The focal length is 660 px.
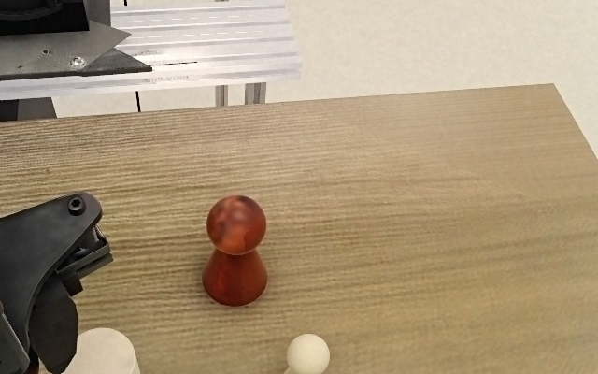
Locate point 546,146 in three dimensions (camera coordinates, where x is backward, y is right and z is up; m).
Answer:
(-0.482, 0.181, 0.030)

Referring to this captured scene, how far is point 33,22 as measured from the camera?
1.596 feet

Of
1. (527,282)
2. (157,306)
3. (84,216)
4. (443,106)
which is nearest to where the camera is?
(84,216)

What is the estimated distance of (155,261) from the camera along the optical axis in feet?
1.294

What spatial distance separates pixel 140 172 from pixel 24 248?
25.3cm

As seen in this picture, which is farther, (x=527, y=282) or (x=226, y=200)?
(x=527, y=282)

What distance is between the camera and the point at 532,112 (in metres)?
0.502

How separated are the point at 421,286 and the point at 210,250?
13.1 centimetres

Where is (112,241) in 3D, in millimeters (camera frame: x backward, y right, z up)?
(-400, -113, -33)

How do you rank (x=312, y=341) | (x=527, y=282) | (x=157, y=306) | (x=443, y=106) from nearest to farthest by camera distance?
(x=312, y=341), (x=157, y=306), (x=527, y=282), (x=443, y=106)

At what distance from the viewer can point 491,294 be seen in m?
0.402

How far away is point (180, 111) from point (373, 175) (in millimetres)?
144

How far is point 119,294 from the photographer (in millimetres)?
379

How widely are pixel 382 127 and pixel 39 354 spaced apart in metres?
0.320

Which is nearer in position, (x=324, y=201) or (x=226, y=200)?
(x=226, y=200)

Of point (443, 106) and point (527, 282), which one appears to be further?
point (443, 106)

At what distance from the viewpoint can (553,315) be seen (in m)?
0.398

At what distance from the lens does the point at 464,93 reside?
50.8 centimetres

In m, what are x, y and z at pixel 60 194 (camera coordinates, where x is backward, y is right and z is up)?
(-0.417, -0.151, -0.005)

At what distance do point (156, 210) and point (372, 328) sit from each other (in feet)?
0.501

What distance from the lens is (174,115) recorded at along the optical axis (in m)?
0.466

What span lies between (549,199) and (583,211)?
0.077 ft

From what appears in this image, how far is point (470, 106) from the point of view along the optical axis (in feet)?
1.642
